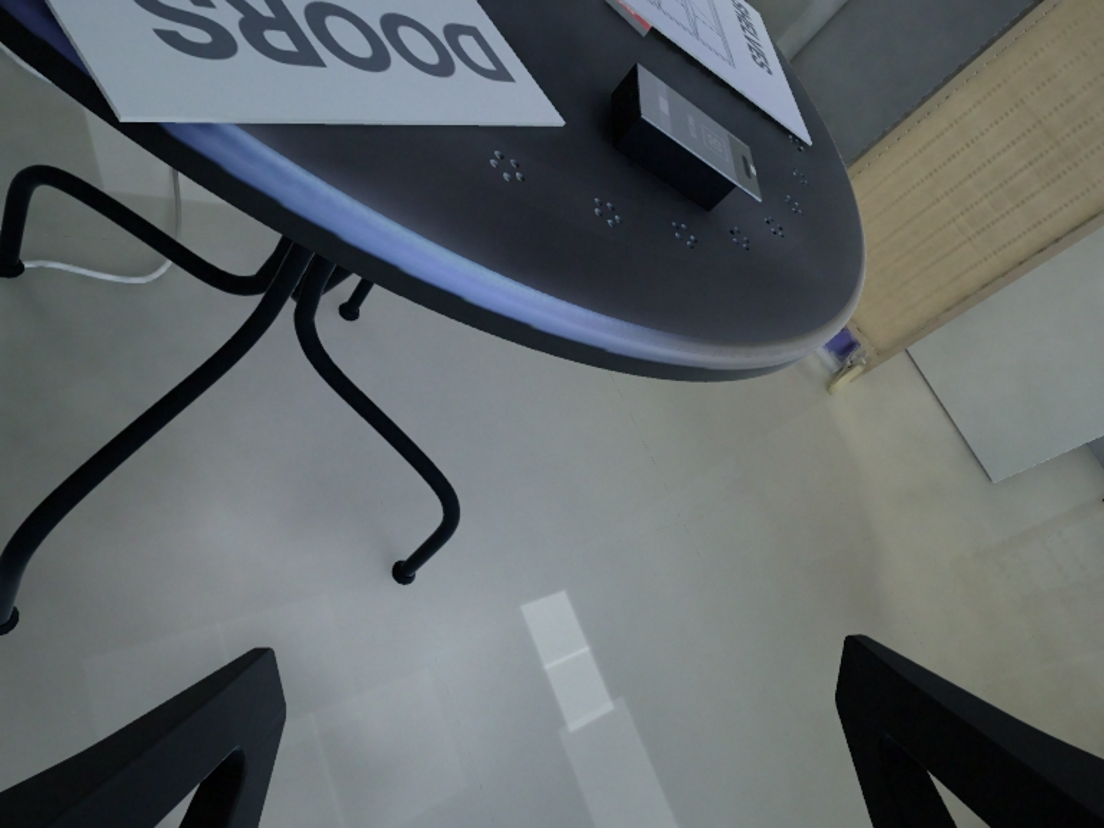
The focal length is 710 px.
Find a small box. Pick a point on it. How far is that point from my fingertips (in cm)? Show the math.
Where the fingertips would meet: at (559, 671), depth ~ 11.4 cm
Small box: at (706, 148), depth ~ 37.5 cm
Forward = object depth - fingertip depth = 37.5 - 11.4 = 26.1 cm
Right of the fingertips ~ 8.0 cm
Down from the fingertips ~ -18.1 cm
Distance = sqrt(forward**2 + right**2 + down**2) = sqrt(26.1**2 + 8.0**2 + (-18.1)**2) = 32.8 cm
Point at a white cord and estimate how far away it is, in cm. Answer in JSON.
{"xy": [158, 272], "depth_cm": 97.7}
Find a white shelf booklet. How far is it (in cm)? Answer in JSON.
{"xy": [758, 68], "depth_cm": 57.8}
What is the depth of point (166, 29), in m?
0.218
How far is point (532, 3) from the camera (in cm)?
39.6
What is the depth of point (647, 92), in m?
0.366
